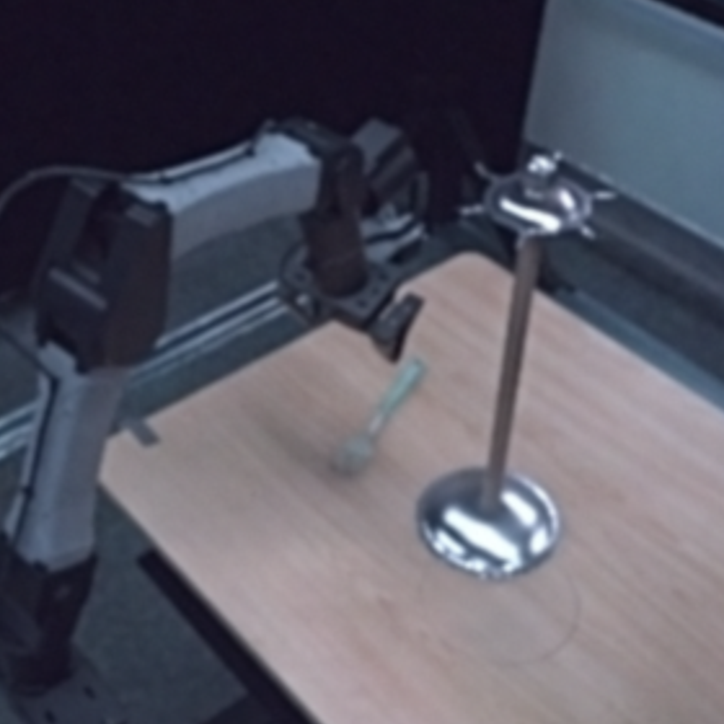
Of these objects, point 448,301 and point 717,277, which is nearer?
point 448,301

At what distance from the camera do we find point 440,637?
3.724 feet

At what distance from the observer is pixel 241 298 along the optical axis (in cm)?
242.4

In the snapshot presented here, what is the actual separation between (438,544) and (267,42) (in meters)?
1.525

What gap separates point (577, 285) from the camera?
2.516 meters

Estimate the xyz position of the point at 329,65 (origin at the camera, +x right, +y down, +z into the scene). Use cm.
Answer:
(-7.0, -62.6, 255.7)

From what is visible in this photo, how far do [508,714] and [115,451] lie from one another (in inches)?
19.87

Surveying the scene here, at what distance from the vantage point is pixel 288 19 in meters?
2.487

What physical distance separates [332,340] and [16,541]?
0.561m

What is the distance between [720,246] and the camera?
2.526 metres

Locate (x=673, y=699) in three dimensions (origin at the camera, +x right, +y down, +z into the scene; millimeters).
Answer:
(275, 300, 1095)

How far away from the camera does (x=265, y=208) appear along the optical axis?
0.993 metres

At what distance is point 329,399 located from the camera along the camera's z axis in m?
1.373

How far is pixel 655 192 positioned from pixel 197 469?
1603 millimetres

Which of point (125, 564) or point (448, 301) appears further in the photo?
point (125, 564)

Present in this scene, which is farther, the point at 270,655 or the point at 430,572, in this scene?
the point at 430,572

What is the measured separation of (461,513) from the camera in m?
1.227
